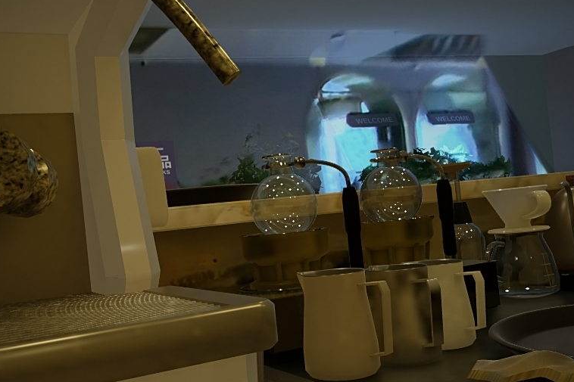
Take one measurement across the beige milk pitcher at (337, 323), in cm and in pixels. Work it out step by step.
Actual size ≈ 9.8 cm
Edges: (303, 327), (391, 319)
Size in pixels = √((391 − 303)² + (327 − 319)²) = 88 px
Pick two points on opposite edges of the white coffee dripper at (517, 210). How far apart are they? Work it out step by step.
Actual size ≈ 7.7 cm
Edges: (515, 187), (520, 232)
Size in pixels = √((520 − 515)² + (232 − 187)²) = 45 px
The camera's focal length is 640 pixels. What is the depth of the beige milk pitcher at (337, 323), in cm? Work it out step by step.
Depth = focal length × actual size ÷ size in pixels = 640 × 9.8 ÷ 88 = 71.3 cm
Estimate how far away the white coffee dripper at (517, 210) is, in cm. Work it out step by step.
Depth = focal length × actual size ÷ size in pixels = 640 × 7.7 ÷ 45 = 109.5 cm
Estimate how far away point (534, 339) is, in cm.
77.4
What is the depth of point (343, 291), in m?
0.696
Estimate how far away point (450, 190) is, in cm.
96.8
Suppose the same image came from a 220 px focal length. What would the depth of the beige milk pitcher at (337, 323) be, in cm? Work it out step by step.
Depth = focal length × actual size ÷ size in pixels = 220 × 9.8 ÷ 88 = 24.5 cm
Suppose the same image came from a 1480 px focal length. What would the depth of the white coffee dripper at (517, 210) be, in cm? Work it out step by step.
Depth = focal length × actual size ÷ size in pixels = 1480 × 7.7 ÷ 45 = 253.2 cm
